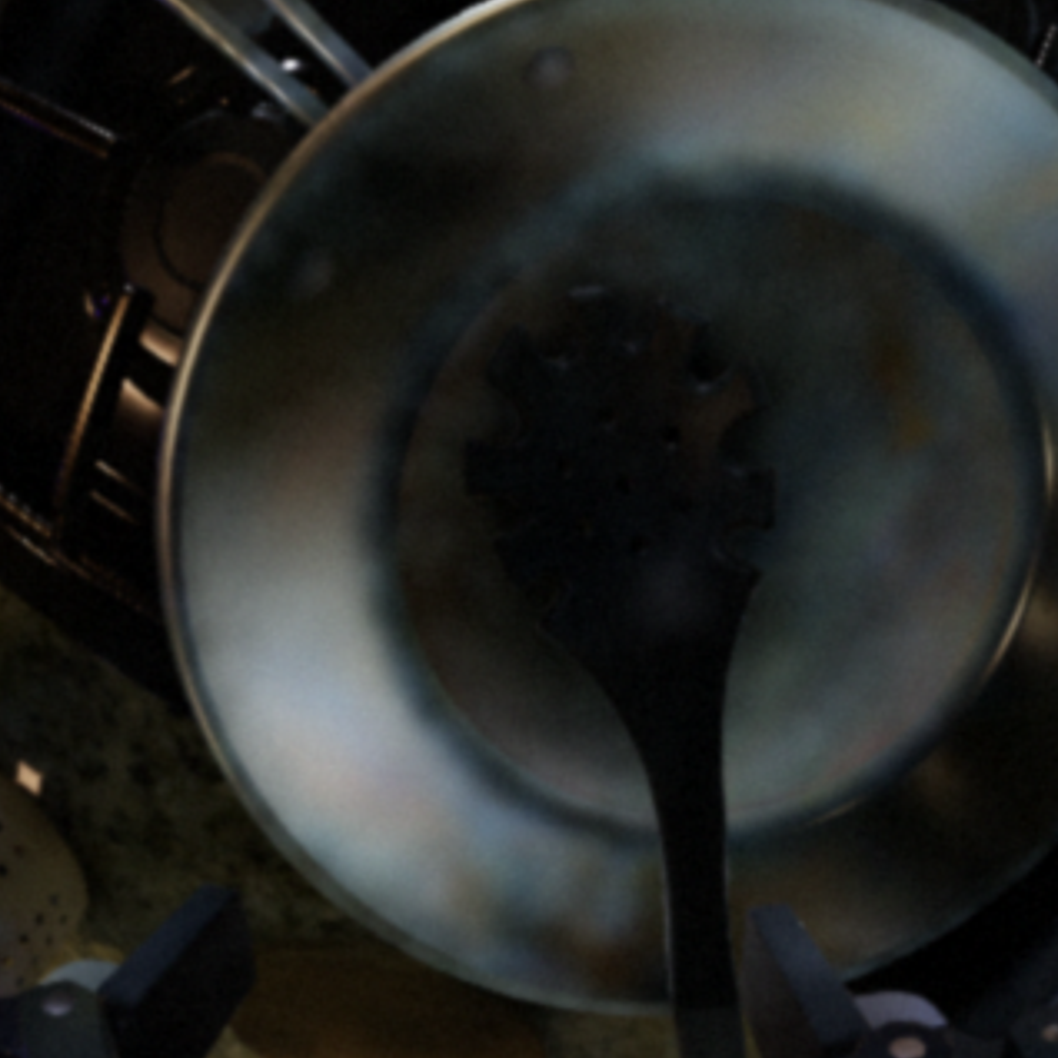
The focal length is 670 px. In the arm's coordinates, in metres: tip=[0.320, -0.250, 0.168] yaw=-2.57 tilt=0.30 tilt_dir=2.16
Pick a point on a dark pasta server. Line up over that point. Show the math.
Dark pasta server: at (663, 653)
Where the gripper would land: (512, 705)
Offset right in the picture ≈ 0.035 m
Offset up in the picture ≈ 0.036 m
Picture right, in the arm's axes = (cos(yaw), sin(yaw)) = (cos(-2.57), sin(-2.57)) = (-0.841, -0.541)
Picture up, in the arm's axes = (-sin(yaw), cos(yaw)) = (0.541, -0.841)
Move = offset right * picture right + offset up * picture up = 0.035 * (-0.841, -0.541) + 0.036 * (0.541, -0.841) = (-0.010, -0.049) m
Target = tip + move = (0.320, -0.250) + (-0.010, -0.049) = (0.310, -0.299) m
Distance to move = sqrt((-0.010)^2 + (-0.049)^2) = 0.050 m
Lined up before moving (within 0.02 m)? 0.050 >= 0.02, so no
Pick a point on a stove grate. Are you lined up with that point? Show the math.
Stove grate: at (114, 351)
Where the gripper would land: (512, 705)
Offset right in the picture ≈ -0.116 m
Offset up in the picture ≈ 0.106 m
Picture right, in the arm's axes = (cos(yaw), sin(yaw)) = (cos(-2.57), sin(-2.57)) = (-0.841, -0.541)
Picture up, in the arm's axes = (-sin(yaw), cos(yaw)) = (0.541, -0.841)
Move = offset right * picture right + offset up * picture up = -0.116 * (-0.841, -0.541) + 0.106 * (0.541, -0.841) = (0.155, -0.026) m
Target = tip + move = (0.320, -0.250) + (0.155, -0.026) = (0.475, -0.276) m
Distance to move = sqrt(0.155^2 + (-0.026)^2) = 0.157 m
Lined up (within 0.02 m)? 0.157 >= 0.02, so no
